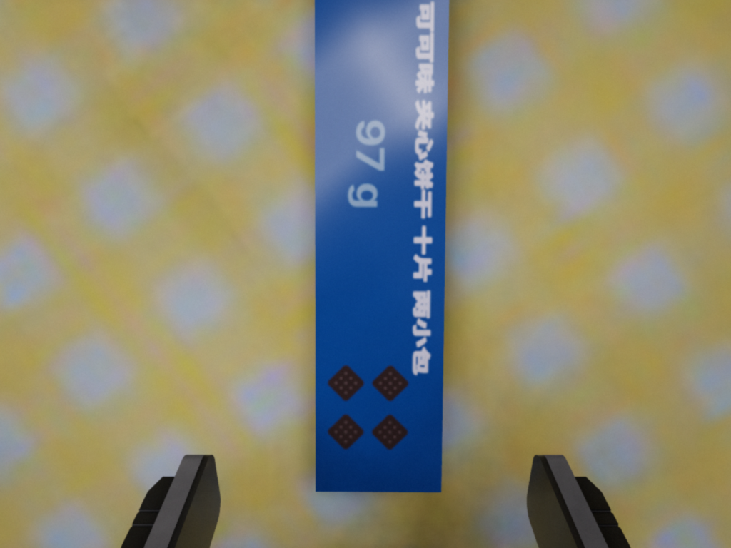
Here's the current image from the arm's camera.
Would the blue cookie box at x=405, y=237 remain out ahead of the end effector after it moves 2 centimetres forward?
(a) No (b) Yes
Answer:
b
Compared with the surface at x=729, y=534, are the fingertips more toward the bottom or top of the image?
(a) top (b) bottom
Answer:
a
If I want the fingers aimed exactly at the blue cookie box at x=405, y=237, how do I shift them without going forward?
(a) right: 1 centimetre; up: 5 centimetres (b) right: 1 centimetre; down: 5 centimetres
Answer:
a
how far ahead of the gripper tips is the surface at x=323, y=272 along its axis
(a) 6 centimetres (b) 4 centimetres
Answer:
a
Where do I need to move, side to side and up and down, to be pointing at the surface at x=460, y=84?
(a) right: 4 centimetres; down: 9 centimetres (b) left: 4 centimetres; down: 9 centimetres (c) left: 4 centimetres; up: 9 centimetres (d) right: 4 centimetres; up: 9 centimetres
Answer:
d
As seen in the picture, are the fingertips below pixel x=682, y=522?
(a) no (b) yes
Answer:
a
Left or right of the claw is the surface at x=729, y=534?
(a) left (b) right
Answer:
b
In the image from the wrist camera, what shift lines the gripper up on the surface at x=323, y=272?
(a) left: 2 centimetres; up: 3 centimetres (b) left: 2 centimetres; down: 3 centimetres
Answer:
a
